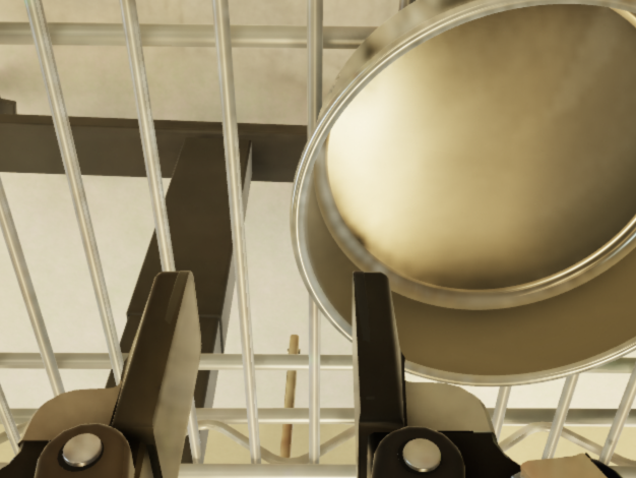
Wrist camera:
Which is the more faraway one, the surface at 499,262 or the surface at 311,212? surface at 499,262
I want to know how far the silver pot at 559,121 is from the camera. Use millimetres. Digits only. 164
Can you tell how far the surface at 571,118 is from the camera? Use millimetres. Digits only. 163
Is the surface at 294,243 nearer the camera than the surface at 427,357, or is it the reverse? surface at 294,243
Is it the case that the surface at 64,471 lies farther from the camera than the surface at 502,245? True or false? false
